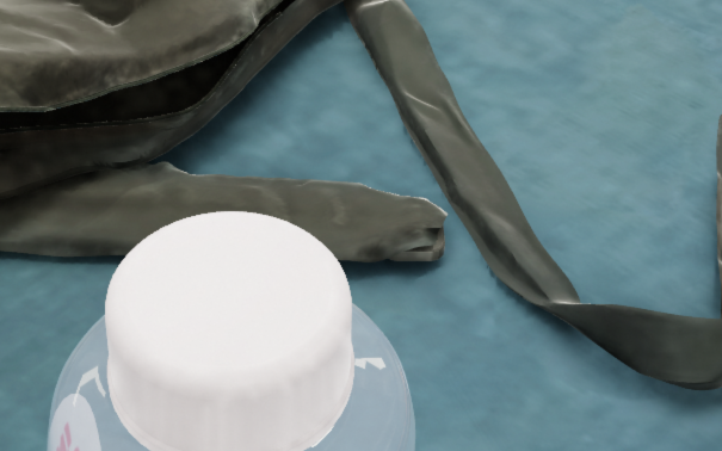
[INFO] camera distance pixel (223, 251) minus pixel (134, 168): -25.8 cm.
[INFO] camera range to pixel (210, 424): 14.1 cm.
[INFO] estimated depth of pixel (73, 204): 39.6 cm.
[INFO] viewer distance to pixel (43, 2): 42.0 cm.
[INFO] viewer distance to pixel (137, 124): 41.4 cm.
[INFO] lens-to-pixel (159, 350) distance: 13.9 cm.
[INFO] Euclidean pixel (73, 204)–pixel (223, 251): 25.8 cm.
